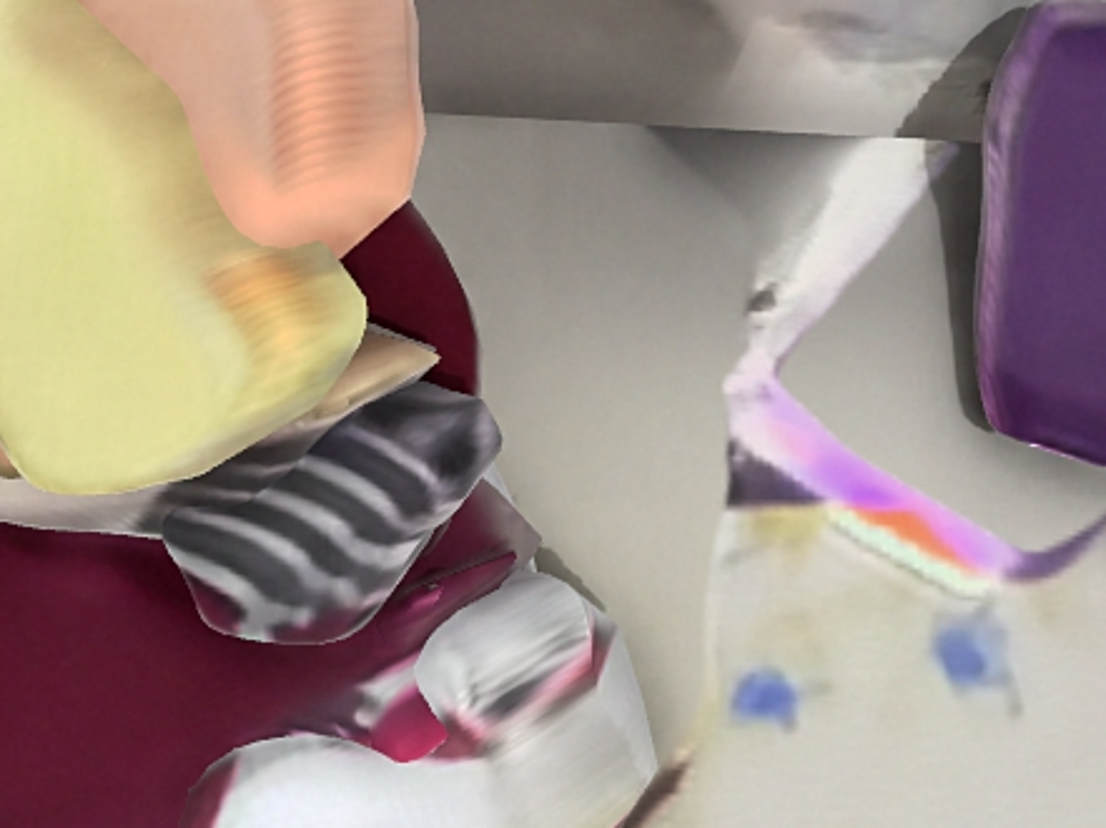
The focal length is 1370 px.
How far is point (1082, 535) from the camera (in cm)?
30.4
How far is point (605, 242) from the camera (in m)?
0.338
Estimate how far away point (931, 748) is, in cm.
27.6
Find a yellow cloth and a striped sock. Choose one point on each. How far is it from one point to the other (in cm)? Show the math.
Yellow cloth: at (43, 196), depth ≈ 15.5 cm
Striped sock: at (287, 570), depth ≈ 19.3 cm
Gap in the image plane ≈ 5.0 cm
Depth gap = 19.3 - 15.5 = 3.8 cm
Distance = sqrt(gap in the image plane^2 + depth gap^2) = sqrt(5.0^2 + 3.8^2) = 6.3 cm
